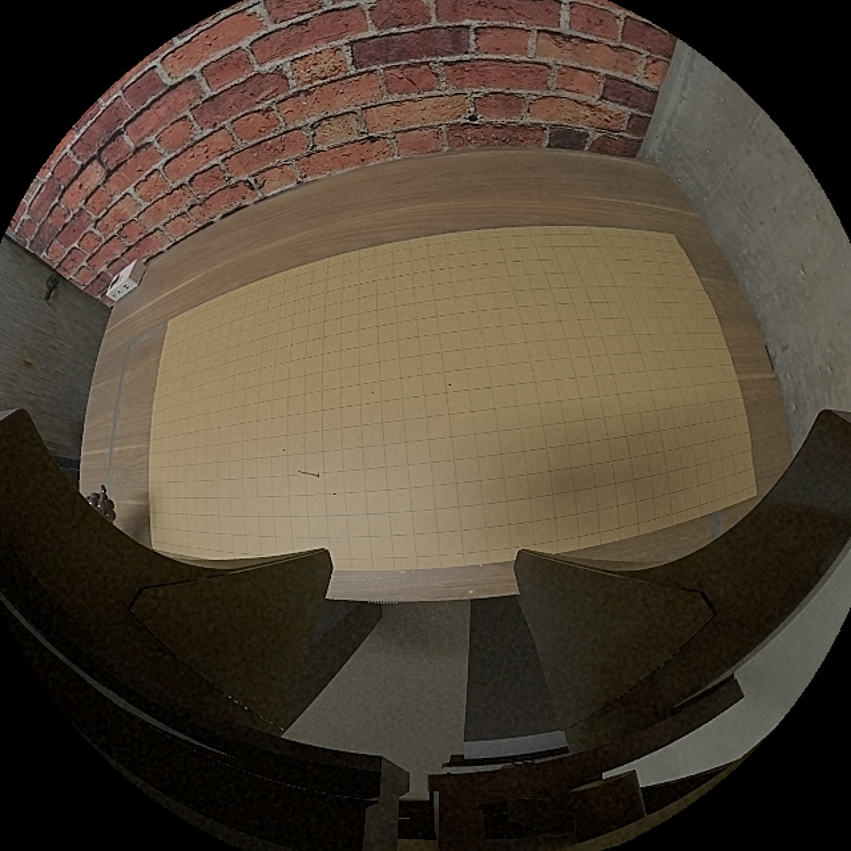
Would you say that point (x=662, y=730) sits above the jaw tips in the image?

No.

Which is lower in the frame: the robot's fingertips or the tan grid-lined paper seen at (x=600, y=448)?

The robot's fingertips are lower in the frame.

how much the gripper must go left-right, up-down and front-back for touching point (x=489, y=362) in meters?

Head 0.08 m to the right, 0.01 m up and 0.27 m forward.

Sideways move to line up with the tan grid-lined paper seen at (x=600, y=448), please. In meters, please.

Something like 0.20 m to the right.

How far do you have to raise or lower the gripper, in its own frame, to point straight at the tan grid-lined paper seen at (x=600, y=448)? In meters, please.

The gripper's vertical error to the tan grid-lined paper seen at (x=600, y=448), expressed in its own frame, is 0.07 m down.

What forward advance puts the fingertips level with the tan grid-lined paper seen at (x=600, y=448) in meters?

0.19 m ahead.

